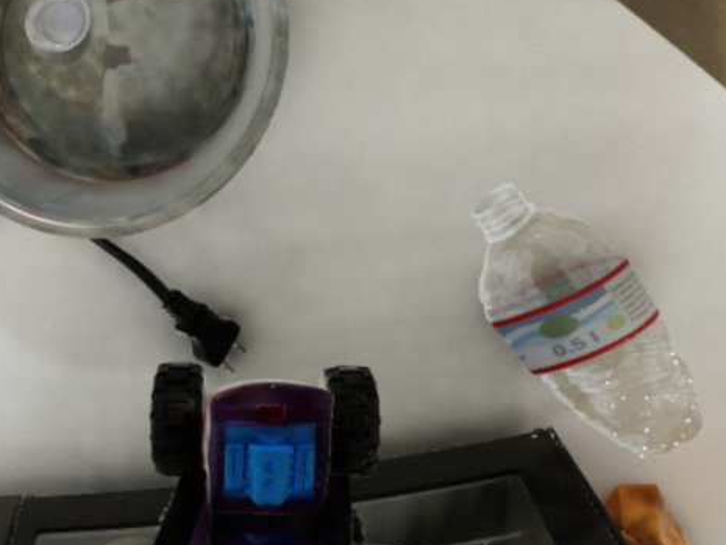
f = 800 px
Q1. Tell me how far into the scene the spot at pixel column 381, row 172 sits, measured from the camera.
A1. Estimated at 0.395 m.

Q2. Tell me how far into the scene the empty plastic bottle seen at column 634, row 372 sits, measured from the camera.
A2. Estimated at 0.397 m.

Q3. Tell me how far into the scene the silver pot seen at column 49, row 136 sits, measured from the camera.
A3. Estimated at 0.360 m.

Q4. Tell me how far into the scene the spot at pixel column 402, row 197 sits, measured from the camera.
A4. Estimated at 0.401 m.

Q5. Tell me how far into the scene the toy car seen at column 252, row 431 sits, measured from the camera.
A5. Estimated at 0.160 m.

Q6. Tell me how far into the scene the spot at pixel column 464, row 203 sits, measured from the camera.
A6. Estimated at 0.407 m.

